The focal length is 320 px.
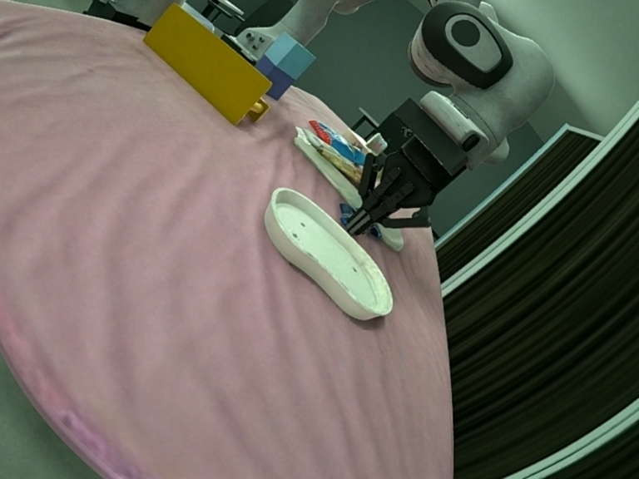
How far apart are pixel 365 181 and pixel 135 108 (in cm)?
28.8

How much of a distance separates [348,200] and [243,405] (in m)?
0.419

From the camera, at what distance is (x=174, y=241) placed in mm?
195

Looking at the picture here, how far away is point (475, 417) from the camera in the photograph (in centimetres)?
67.4

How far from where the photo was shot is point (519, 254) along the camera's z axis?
0.844 metres

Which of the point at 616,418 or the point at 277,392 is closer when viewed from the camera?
the point at 277,392

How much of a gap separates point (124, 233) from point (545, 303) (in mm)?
905

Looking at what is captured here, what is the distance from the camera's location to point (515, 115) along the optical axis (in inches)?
11.90

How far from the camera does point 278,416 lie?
162 mm

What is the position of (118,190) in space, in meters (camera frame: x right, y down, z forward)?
(-0.134, -0.033, 0.183)

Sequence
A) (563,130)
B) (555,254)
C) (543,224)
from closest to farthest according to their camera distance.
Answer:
(555,254) → (543,224) → (563,130)

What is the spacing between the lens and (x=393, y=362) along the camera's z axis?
293mm

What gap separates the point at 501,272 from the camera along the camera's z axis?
869mm

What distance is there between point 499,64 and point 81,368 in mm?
417

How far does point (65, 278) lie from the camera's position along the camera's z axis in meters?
0.121

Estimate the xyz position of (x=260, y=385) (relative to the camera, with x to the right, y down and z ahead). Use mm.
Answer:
(-34, 83, 169)

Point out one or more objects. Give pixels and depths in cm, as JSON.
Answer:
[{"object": "light blue cube", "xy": [280, 54], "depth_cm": 61.0}, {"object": "brown snack bag", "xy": [339, 160], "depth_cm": 60.8}, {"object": "white plastic tray", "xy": [320, 234], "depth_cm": 35.0}, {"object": "yellow plastic rack", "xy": [185, 49], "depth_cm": 37.7}]

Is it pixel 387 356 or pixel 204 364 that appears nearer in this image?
pixel 204 364
